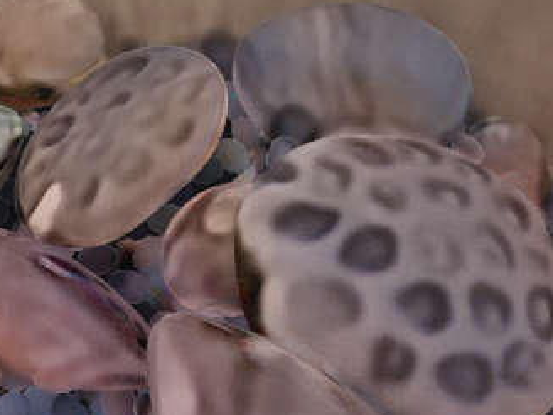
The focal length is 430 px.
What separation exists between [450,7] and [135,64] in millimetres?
117

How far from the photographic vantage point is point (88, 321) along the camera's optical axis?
0.090 meters

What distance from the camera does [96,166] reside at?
4.44 inches

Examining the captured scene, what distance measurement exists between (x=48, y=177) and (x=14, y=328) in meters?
0.046

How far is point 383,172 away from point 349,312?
43 millimetres

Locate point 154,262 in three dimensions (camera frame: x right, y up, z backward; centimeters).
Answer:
(-3.9, -1.7, -13.3)

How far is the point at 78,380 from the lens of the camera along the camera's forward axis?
9.4 cm

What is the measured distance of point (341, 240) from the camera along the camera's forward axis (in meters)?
0.101

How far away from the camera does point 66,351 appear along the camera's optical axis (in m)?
0.089

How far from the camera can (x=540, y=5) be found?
13.0 centimetres

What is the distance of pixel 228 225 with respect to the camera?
118mm

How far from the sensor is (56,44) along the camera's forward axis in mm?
139

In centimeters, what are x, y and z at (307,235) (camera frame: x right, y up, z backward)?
(0.7, -0.7, -10.3)

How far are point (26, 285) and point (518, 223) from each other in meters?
0.133

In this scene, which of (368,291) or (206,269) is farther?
(206,269)

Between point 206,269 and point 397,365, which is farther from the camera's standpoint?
point 206,269

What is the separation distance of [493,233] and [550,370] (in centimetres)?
4.1

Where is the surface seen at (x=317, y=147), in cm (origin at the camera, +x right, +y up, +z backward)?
(1.1, 1.7, -12.0)

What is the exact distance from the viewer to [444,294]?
0.096m

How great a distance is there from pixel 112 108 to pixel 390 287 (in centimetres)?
9.6
